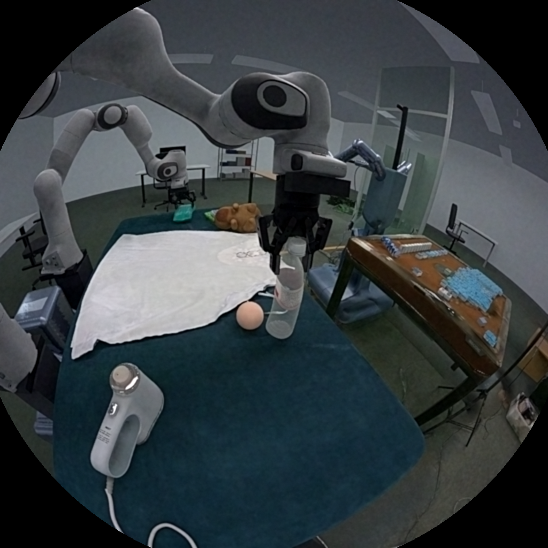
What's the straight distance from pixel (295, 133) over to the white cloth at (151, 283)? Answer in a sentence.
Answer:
Between pixel (295, 133) and the white cloth at (151, 283), the distance is 55.6 cm.
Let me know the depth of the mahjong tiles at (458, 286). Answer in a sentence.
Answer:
The picture puts the mahjong tiles at (458, 286) at a depth of 73.8 cm.
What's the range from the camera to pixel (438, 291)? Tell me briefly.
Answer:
Pixel (438, 291) sits 70.5 cm from the camera.
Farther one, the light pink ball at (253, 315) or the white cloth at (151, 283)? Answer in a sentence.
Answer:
As for the light pink ball at (253, 315) and the white cloth at (151, 283), the farther away is the white cloth.
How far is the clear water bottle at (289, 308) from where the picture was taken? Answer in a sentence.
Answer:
Relative to the camera, the clear water bottle at (289, 308) sits at a depth of 38.3 cm.
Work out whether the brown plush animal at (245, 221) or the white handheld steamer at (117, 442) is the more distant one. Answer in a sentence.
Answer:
As for the brown plush animal at (245, 221) and the white handheld steamer at (117, 442), the farther away is the brown plush animal.
